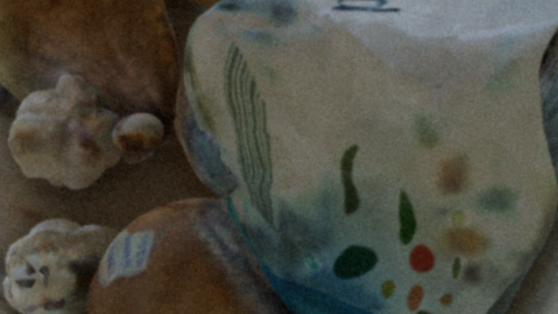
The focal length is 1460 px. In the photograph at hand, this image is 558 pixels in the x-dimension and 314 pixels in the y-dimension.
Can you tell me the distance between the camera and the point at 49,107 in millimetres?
504

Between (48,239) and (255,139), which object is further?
(48,239)

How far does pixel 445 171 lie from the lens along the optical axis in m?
0.424

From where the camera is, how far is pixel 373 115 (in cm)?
42.7

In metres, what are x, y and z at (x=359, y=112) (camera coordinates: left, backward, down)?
(-0.024, -0.428, -0.013)

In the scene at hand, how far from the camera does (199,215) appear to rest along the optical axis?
472 millimetres

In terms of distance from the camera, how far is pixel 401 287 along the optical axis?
0.428 metres

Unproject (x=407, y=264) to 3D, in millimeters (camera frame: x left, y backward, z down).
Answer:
(-38, -430, 31)

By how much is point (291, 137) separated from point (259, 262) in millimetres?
47

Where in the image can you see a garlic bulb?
(93, 139)

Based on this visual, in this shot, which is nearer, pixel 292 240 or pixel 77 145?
pixel 292 240

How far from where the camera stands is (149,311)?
0.457 meters

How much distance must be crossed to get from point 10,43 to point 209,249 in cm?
11.9

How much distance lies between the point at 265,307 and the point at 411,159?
0.069 metres

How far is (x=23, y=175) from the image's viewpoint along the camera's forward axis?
547mm

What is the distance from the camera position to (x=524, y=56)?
41.3cm

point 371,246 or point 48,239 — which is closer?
point 371,246

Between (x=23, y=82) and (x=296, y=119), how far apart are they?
0.449 feet
